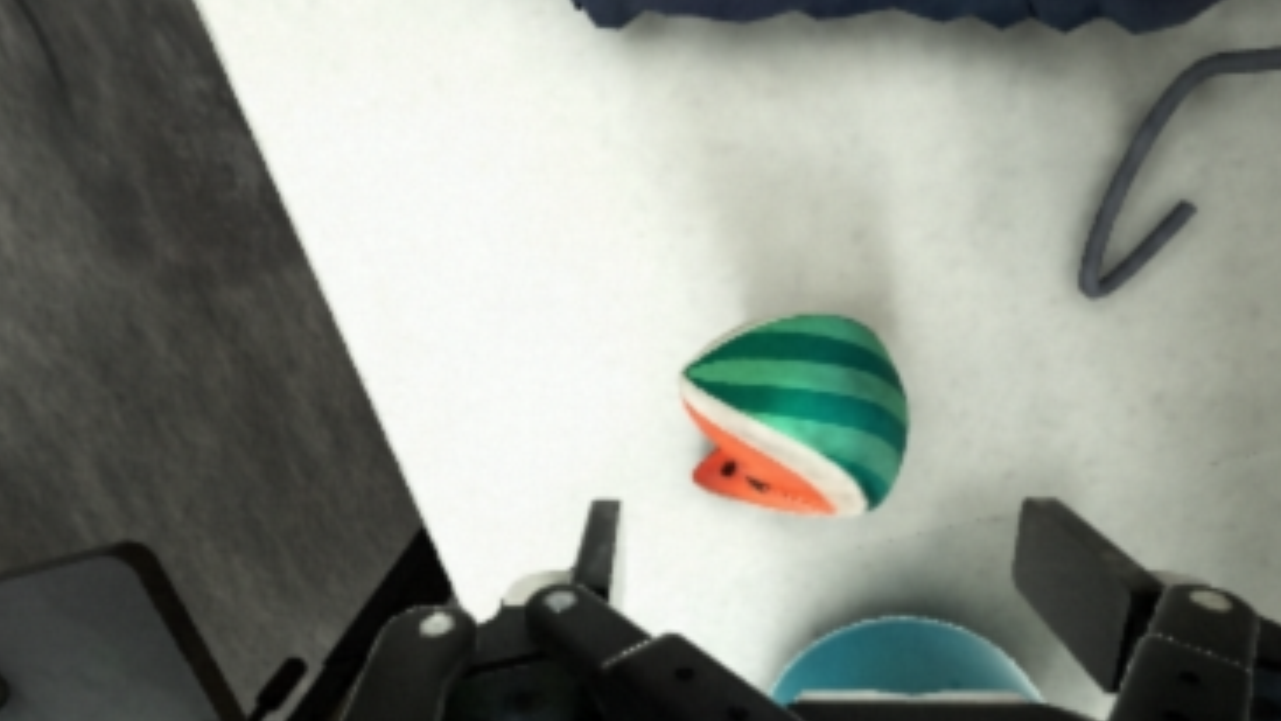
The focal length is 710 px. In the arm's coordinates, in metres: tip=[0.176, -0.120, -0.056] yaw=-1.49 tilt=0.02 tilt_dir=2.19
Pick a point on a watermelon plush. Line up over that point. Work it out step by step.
Watermelon plush: pixel (782, 386)
Spot straight below the gripper: (793, 473)
Gap right in the image ≈ -0.003 m
Gap up in the image ≈ 0.024 m
Image right, in the arm's axes = (cos(yaw), sin(yaw)) = (cos(-1.49), sin(-1.49)) = (0.081, -0.997)
Image up, in the arm's axes = (-sin(yaw), cos(yaw)) = (0.997, 0.081)
Move = gap right × image right + gap up × image up = -0.003 × (0.081, -0.997) + 0.024 × (0.997, 0.081) = (0.024, 0.005) m
Goal = tip + move = (0.176, -0.120) + (0.024, 0.005) = (0.200, -0.115) m
Length of the move = √(0.024² + 0.005²) = 0.025 m
Already lined up (within 0.02 m)? 0.025 ≥ 0.02, so no
